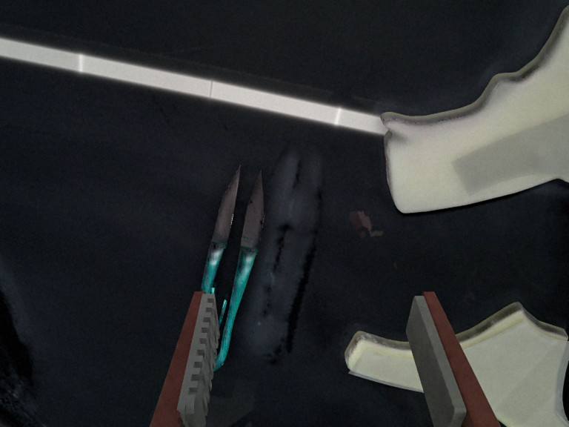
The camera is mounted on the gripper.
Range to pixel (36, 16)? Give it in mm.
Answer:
around 162 mm
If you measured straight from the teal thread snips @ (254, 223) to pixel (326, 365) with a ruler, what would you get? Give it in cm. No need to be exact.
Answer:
around 9 cm
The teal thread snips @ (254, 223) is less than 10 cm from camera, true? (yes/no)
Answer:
no
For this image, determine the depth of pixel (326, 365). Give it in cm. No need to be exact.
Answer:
around 22 cm
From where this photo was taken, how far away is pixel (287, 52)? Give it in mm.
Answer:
around 163 mm
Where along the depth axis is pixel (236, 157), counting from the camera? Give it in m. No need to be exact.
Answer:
around 0.18 m
